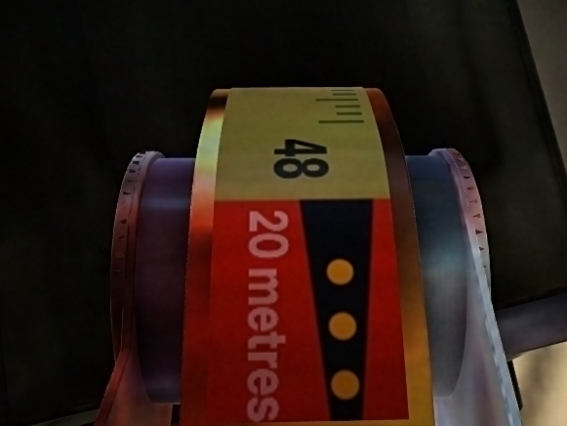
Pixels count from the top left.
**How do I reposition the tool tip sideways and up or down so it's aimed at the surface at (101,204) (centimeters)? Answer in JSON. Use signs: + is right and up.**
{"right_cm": -4.5, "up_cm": 1.0}

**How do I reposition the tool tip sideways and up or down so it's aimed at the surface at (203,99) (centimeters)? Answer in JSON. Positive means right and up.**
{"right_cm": -2.2, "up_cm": 3.3}

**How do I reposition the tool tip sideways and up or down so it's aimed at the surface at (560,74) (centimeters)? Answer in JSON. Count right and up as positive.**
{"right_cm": 12.4, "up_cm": 2.6}

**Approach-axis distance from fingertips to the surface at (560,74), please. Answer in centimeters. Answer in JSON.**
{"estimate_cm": 23.1}

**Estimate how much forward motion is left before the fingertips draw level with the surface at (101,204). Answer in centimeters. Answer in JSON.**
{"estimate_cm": 4.0}

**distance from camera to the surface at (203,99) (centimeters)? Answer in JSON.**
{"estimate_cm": 15.0}

